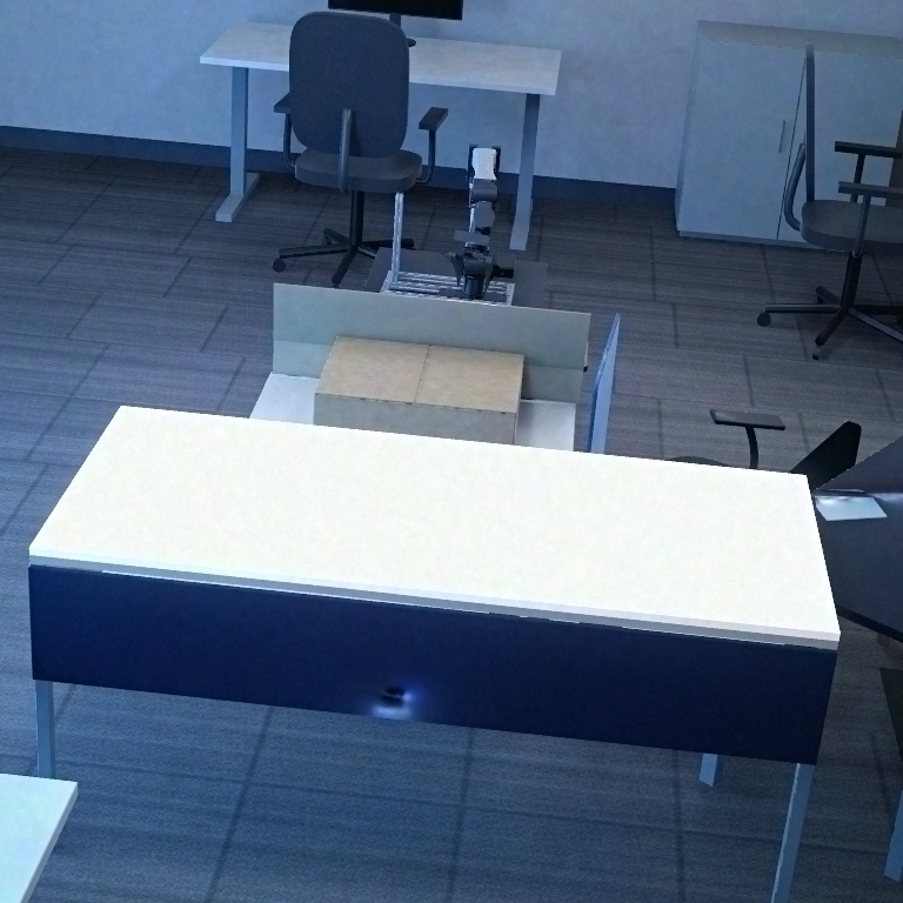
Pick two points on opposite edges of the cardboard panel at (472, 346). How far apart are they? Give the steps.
Real size ~ 82.6 cm
Endpoints: (274, 327), (584, 358)
Size in pixels = sqrt((584 - 274)**2 + (358 - 327)**2) = 312 px
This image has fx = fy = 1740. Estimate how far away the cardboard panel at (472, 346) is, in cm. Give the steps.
Distance = focal length * real size / size in pixels = 1740 * 82.6 / 312 = 460.7 cm
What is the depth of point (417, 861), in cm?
383.0
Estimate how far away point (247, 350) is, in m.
6.371
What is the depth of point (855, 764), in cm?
427.7
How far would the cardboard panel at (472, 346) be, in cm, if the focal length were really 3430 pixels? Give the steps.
Distance = focal length * real size / size in pixels = 3430 * 82.6 / 312 = 908.1 cm
